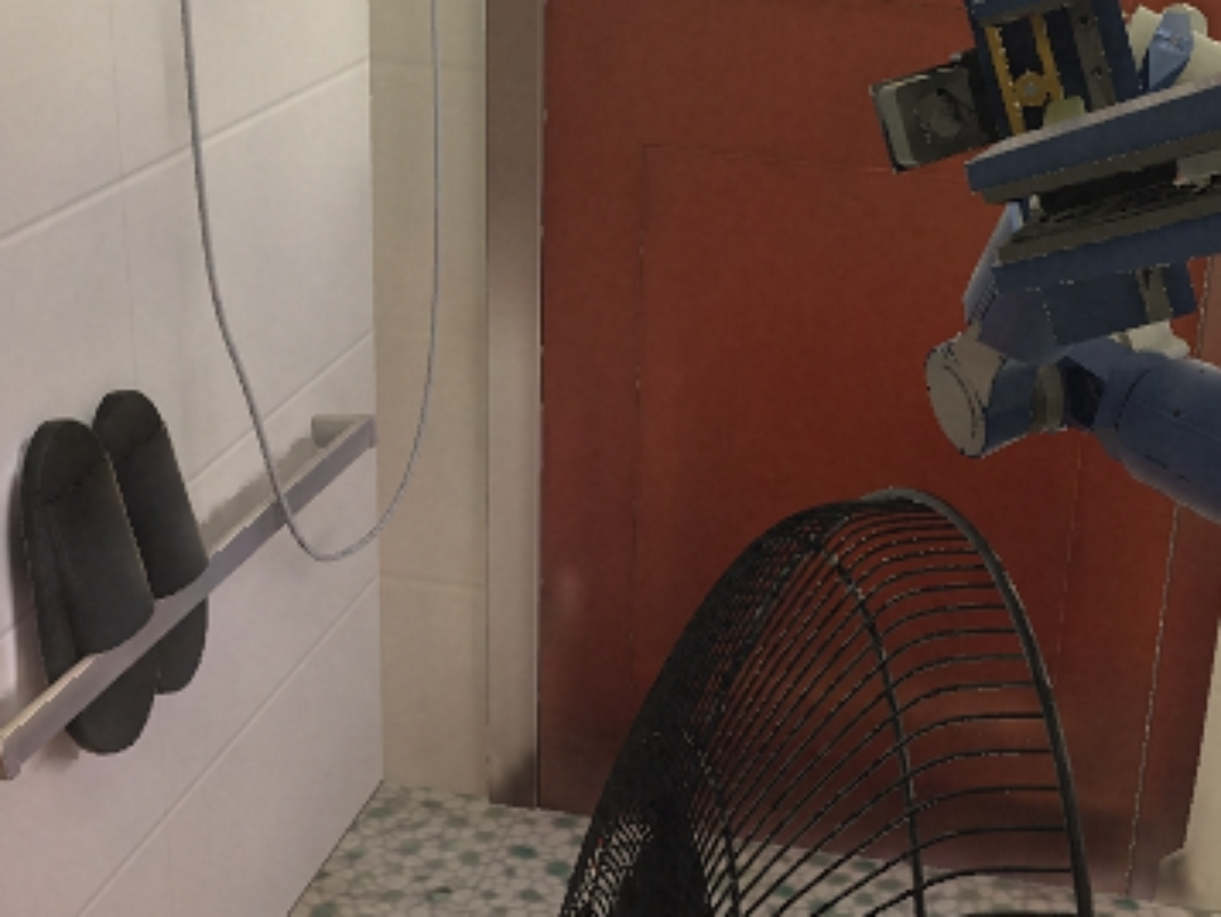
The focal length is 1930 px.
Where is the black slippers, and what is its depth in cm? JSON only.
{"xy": [73, 508], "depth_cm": 146.3}
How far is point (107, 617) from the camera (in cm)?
149.3
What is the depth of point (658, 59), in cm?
196.2
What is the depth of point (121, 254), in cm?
156.7
